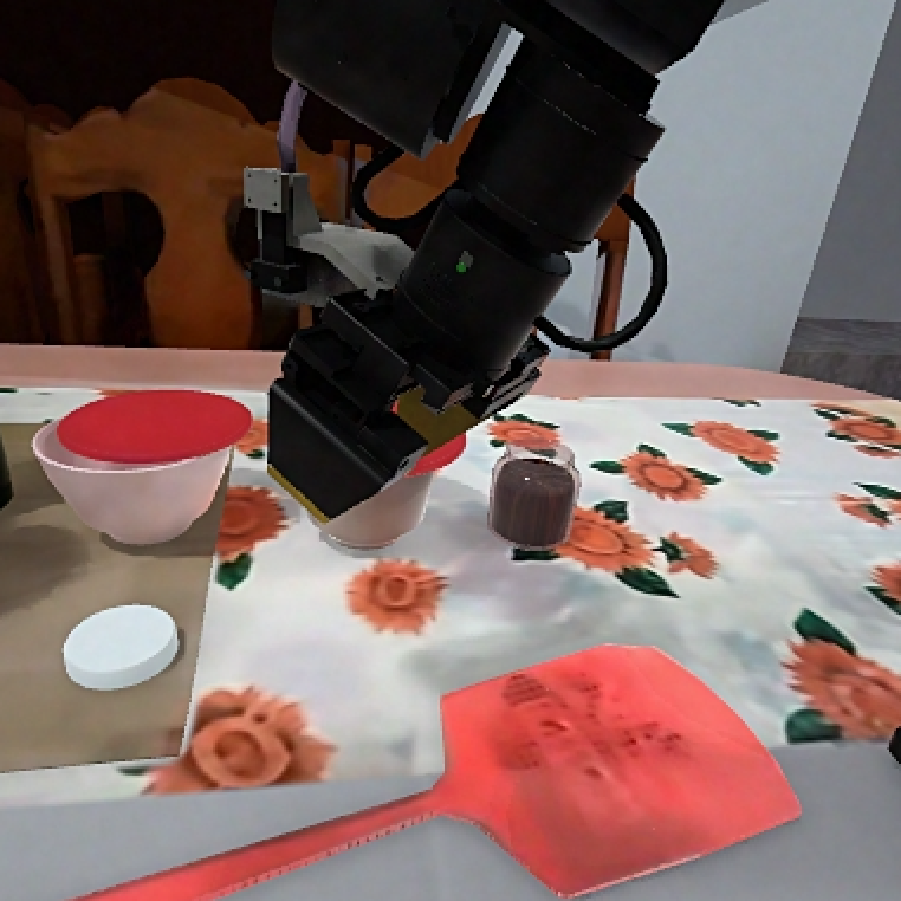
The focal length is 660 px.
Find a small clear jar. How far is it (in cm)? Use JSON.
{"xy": [549, 488], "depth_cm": 46.9}
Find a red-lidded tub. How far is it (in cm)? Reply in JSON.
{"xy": [164, 412], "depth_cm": 47.5}
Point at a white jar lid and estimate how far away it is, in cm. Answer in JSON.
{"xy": [145, 634], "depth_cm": 36.3}
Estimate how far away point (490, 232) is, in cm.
23.9
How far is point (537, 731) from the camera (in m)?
0.334
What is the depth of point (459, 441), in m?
0.468
